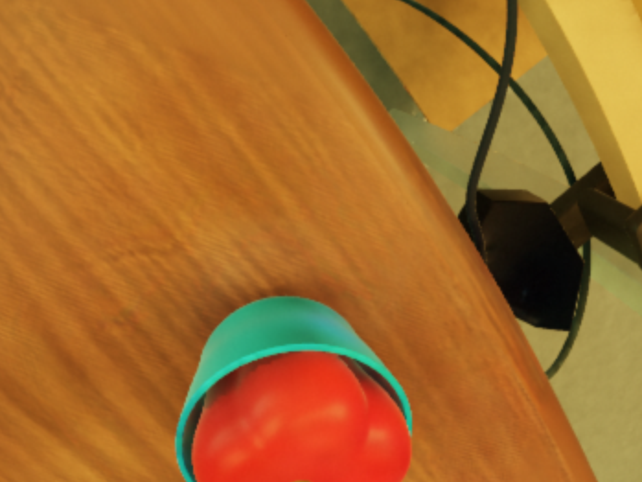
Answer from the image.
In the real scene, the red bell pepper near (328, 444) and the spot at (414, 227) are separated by 7 centimetres, point to point.
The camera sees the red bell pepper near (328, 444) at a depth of 11 centimetres.
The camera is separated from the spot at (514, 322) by 18 centimetres.
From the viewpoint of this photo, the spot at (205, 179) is 15 centimetres away.
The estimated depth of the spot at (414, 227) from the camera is 16 centimetres.
